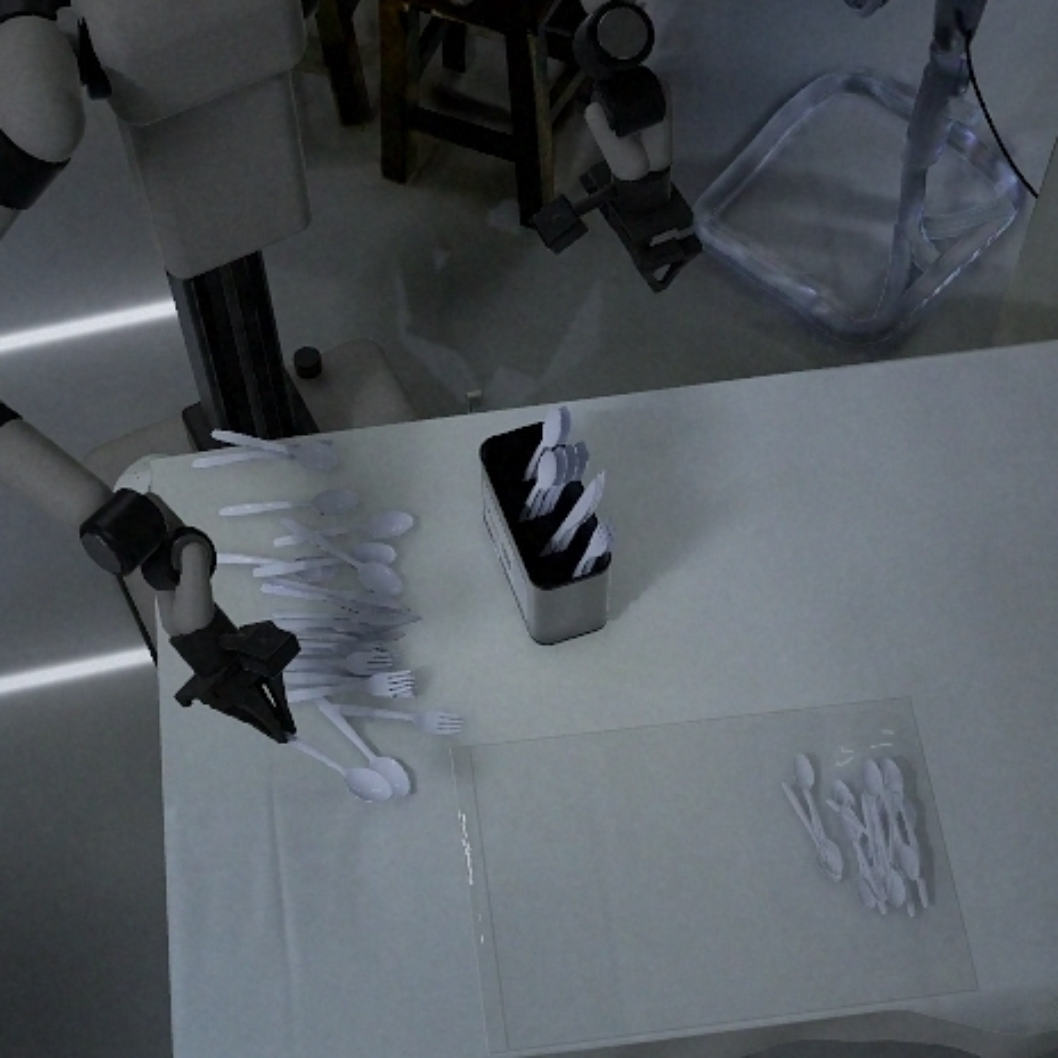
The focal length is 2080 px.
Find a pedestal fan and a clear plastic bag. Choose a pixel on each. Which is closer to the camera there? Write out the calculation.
Pedestal fan: pixel (897, 308), depth ≈ 313.2 cm
Clear plastic bag: pixel (826, 840), depth ≈ 198.2 cm
Comparison: 198.2 < 313.2
Answer: clear plastic bag
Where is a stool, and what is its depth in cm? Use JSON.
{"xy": [514, 5], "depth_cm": 294.2}
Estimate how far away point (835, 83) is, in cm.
336.2
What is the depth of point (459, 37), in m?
3.39
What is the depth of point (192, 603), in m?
1.90
